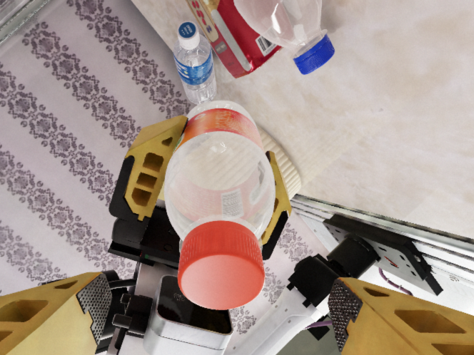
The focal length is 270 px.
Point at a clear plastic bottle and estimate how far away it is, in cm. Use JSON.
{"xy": [228, 182], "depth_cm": 10.8}
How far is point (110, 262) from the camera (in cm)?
72.9
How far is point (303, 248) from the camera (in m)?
0.833
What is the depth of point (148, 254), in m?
0.185
